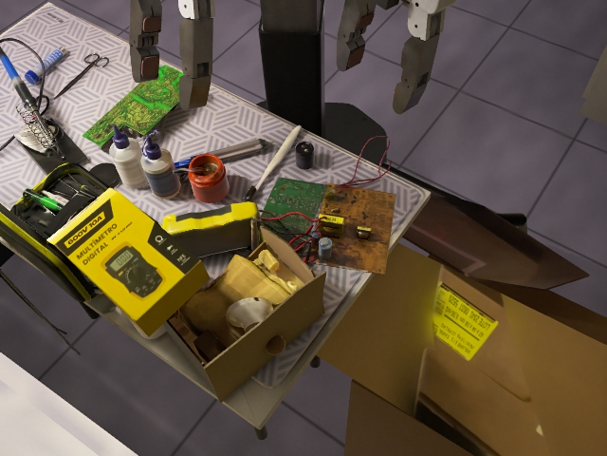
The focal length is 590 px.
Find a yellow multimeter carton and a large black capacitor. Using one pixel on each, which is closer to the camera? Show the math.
Yellow multimeter carton: pixel (99, 234), depth ~ 78.3 cm
Large black capacitor: pixel (304, 158), depth ~ 104.7 cm
Depths: 78.3 < 104.7
Closer: yellow multimeter carton
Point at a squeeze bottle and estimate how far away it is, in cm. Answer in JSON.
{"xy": [165, 180], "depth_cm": 100.6}
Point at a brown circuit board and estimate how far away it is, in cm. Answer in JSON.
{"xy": [367, 234], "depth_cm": 97.2}
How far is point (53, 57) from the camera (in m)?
1.242
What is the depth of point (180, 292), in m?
0.764
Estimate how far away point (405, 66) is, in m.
0.799
